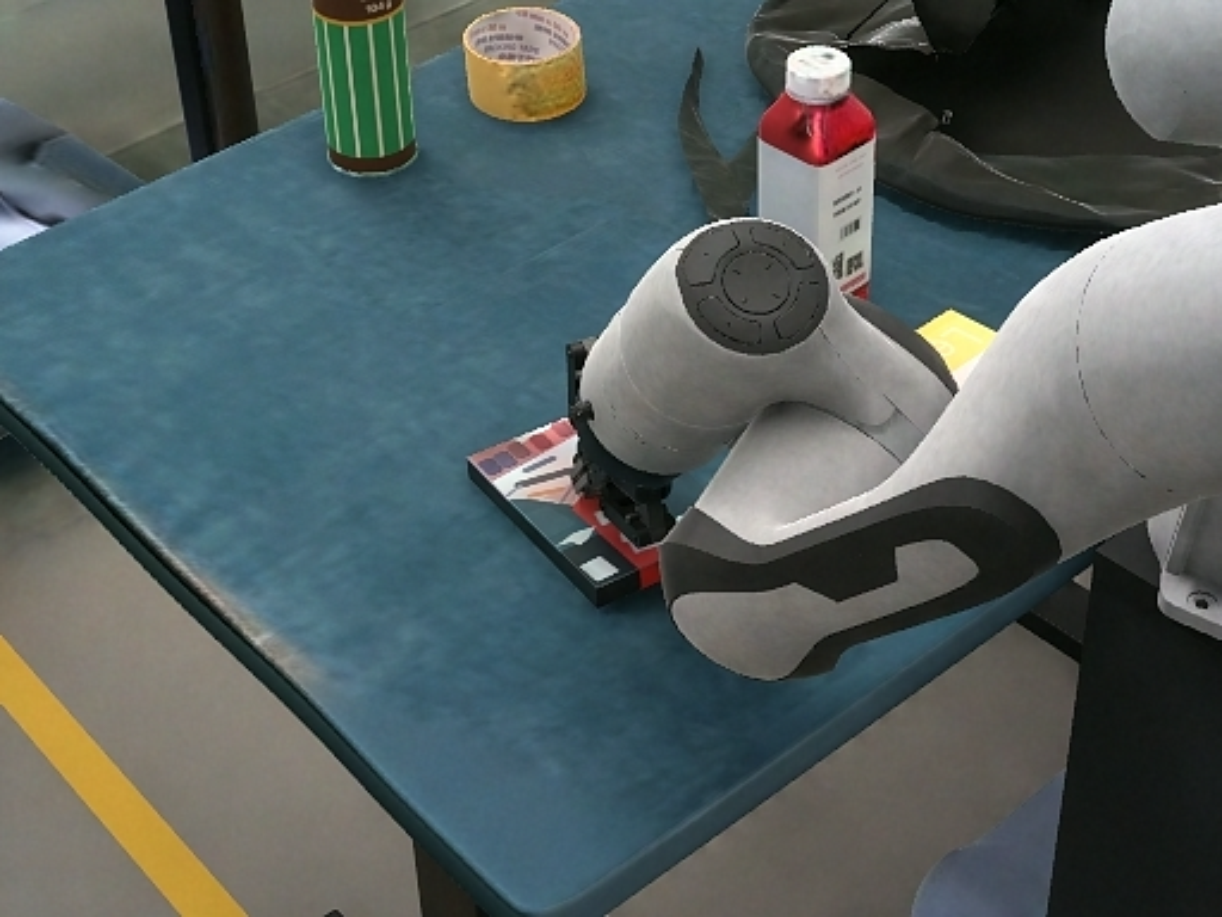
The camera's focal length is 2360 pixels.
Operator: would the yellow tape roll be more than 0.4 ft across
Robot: no
